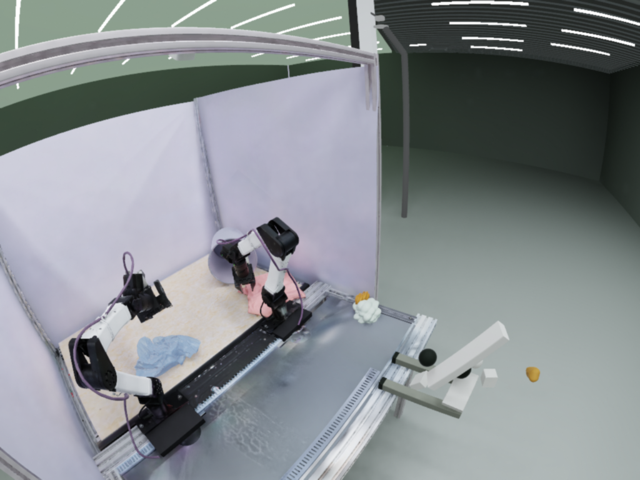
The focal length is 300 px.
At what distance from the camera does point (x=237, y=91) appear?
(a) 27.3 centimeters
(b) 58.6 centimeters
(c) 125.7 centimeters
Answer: c
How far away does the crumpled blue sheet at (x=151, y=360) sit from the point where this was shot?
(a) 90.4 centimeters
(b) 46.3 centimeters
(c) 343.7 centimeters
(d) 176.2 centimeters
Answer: a
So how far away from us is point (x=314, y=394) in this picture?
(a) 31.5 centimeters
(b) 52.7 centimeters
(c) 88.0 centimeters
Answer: c
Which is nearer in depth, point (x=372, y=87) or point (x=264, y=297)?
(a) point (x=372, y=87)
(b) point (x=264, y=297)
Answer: a
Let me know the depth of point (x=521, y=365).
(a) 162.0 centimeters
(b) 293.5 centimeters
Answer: a
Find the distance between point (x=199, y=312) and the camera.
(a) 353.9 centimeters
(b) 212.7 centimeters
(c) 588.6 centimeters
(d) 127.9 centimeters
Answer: d
